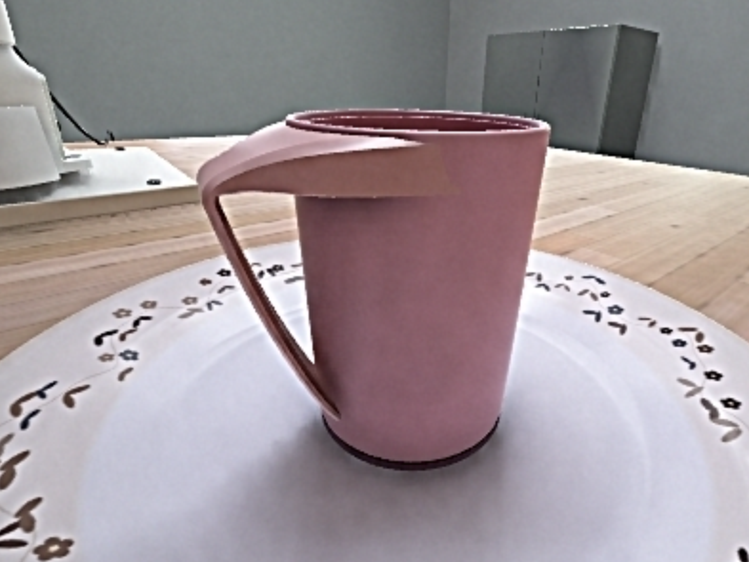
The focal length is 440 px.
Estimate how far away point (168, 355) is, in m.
0.171
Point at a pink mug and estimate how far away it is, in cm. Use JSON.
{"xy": [378, 218], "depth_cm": 10.1}
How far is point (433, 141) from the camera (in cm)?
9.3
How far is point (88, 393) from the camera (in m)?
0.142
